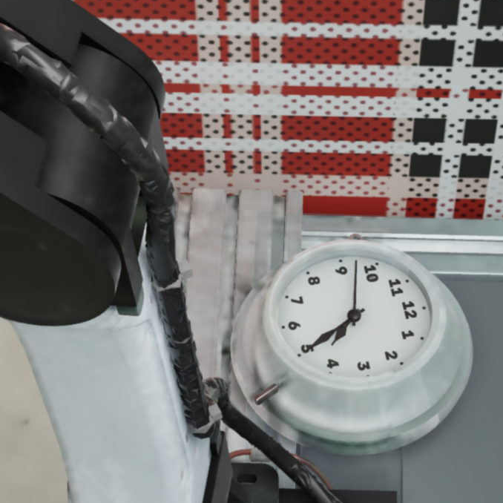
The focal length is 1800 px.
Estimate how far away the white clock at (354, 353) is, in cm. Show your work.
True size ≈ 13.1 cm
Edges: (271, 270), (431, 430)
Size in the image = √((431 − 271)² + (430 − 270)²) = 226 px
Depth = focal length × true size / size in the image = 1800 × 13.1 / 226 = 104.3 cm
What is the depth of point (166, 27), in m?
1.02
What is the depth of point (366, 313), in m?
1.04
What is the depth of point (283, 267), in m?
1.04
